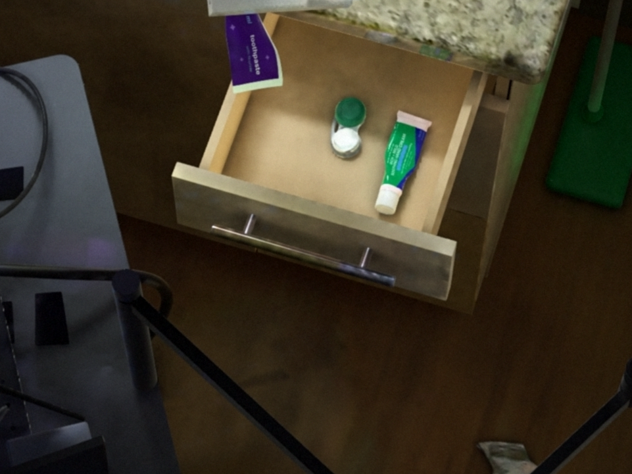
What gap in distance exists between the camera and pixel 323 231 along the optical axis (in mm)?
2363

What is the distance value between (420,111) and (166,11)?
0.306m

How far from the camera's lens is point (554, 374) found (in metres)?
3.109

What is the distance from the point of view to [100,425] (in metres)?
2.325

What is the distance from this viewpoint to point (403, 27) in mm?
2379

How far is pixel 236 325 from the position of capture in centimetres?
313.7

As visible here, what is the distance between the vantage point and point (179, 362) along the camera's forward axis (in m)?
3.115

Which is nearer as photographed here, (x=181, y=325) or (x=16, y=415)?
(x=16, y=415)

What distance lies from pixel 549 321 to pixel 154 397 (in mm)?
937

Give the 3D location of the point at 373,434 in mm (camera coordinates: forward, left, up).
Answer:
(3073, -76, -263)

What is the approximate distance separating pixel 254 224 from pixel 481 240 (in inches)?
20.83

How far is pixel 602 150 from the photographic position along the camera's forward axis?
3.219 m

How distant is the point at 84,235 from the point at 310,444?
75.2 cm

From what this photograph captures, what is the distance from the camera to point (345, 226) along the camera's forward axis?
233.4cm

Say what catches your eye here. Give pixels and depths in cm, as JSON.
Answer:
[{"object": "green tube", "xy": [402, 146], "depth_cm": 246.7}, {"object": "crumpled scrap", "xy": [506, 468], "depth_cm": 303.7}, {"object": "cord", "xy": [43, 112], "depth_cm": 243.6}, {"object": "mop", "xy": [599, 164], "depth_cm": 321.1}, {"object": "purple tube", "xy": [251, 40], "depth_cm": 227.4}]

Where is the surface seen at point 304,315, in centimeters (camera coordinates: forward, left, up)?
(314.3, 1.5, -10.7)

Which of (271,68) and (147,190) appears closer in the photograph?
(271,68)
